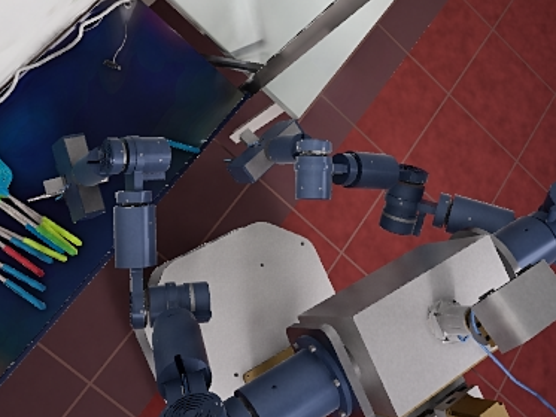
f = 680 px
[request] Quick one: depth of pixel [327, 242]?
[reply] 247 centimetres
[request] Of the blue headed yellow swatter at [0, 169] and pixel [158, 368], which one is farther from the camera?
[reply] The blue headed yellow swatter at [0, 169]
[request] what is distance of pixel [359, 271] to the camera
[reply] 251 centimetres
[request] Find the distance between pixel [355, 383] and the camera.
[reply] 101 centimetres
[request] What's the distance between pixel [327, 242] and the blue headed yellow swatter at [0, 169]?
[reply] 131 centimetres
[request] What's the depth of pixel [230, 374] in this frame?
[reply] 186 centimetres
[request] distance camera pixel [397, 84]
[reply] 269 centimetres
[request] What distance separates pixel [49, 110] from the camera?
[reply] 148 centimetres
